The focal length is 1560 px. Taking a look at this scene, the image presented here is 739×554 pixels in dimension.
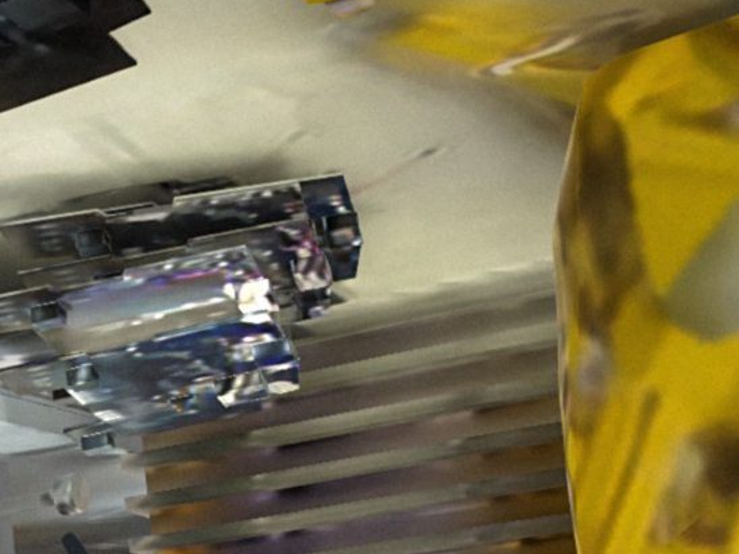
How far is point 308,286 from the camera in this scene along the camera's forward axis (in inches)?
11.08

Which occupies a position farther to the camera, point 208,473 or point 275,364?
point 208,473

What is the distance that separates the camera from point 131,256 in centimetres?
26.5

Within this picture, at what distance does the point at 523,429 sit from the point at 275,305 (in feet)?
0.256

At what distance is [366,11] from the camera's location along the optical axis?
0.696ft

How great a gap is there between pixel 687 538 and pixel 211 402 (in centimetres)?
12.0

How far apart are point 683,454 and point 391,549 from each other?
0.119 metres

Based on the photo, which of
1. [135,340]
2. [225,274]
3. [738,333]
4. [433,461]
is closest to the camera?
[738,333]

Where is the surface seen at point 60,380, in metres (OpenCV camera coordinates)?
(-0.057, 0.019, 0.286)

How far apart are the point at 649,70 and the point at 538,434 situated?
0.395 feet

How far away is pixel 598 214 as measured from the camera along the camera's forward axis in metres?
0.228

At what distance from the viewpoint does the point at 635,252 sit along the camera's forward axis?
0.225 m

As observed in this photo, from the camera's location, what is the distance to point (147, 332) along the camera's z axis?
285 millimetres

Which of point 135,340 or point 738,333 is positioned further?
point 135,340

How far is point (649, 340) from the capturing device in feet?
0.739

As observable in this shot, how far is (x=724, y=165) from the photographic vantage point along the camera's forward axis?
0.716ft

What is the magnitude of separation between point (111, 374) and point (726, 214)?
0.403ft

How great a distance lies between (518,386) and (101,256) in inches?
4.20

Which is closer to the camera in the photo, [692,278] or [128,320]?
[692,278]

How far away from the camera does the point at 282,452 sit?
1.149 ft

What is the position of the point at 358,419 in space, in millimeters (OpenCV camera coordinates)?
(-3, 31, 342)

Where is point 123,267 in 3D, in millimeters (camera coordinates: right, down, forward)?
(-42, -2, 266)

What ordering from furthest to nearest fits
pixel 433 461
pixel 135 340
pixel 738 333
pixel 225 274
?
1. pixel 433 461
2. pixel 135 340
3. pixel 225 274
4. pixel 738 333
